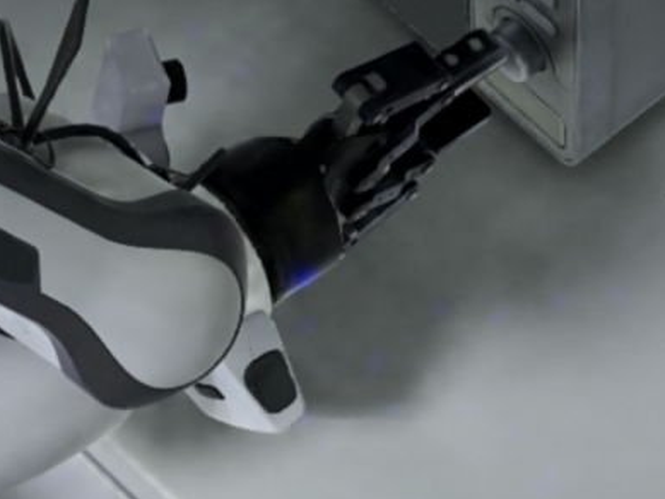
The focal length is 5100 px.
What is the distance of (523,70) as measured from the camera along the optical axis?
8.153 feet

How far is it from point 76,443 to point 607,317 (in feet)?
1.027

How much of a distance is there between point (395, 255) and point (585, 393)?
124mm

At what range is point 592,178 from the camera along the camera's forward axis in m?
2.560

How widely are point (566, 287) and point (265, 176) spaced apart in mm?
206

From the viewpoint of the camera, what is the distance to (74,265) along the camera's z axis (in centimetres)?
218.5

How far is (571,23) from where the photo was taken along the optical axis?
2437 millimetres

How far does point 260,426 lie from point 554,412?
162 millimetres

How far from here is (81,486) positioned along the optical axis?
2.581 m

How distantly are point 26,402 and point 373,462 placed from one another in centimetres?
23.0

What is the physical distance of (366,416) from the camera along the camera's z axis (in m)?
2.490

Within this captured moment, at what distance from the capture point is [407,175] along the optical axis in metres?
2.478

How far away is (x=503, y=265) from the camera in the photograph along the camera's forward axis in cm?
253.4

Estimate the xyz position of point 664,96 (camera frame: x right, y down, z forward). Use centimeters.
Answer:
(16.8, -7.8, 258.6)

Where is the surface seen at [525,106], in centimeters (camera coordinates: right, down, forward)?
(9.6, -7.1, 254.2)

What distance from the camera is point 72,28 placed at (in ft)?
7.064

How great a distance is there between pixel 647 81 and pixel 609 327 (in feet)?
0.408

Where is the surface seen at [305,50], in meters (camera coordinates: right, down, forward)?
(-0.014, -0.102, 2.610)
